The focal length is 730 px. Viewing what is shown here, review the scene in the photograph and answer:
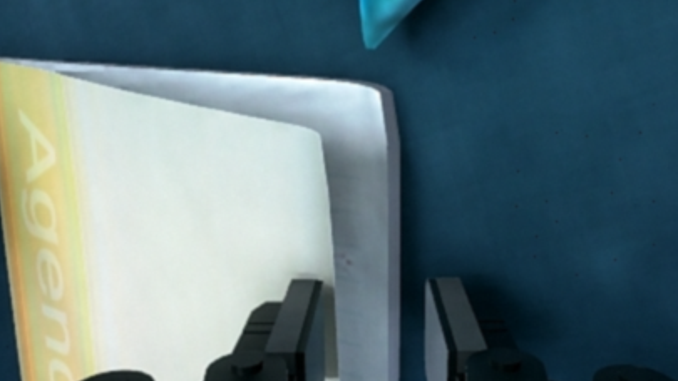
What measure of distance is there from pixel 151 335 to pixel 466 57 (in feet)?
0.36

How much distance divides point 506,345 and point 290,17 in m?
0.09

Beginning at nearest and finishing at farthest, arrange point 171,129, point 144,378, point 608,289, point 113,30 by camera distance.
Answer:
point 144,378 → point 608,289 → point 171,129 → point 113,30

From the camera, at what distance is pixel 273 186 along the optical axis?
15.0 cm

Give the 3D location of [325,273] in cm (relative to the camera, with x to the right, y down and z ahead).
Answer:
(-0.3, 1.7, 14.8)

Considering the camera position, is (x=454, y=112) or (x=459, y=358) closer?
(x=459, y=358)

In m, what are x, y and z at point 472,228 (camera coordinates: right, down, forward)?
(0.029, 0.008, 0.153)

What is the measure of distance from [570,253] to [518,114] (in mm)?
30

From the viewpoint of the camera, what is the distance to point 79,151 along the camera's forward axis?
0.668ft

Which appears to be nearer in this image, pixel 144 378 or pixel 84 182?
pixel 144 378

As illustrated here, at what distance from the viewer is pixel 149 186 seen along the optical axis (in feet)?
0.59

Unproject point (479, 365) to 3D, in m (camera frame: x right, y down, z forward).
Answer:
(0.022, 0.027, 0.109)

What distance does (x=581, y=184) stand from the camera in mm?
138

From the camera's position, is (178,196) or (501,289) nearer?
(501,289)

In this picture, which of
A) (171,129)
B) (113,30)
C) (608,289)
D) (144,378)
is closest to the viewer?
(144,378)

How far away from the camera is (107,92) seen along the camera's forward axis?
18.5cm

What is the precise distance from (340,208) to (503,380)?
0.231 ft

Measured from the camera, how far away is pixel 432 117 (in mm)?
153

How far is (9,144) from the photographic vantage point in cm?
23.1

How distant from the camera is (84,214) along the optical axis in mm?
210

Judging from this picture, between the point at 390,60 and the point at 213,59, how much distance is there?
5.2 centimetres

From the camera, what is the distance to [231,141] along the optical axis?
155 mm

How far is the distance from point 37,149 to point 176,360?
0.08m
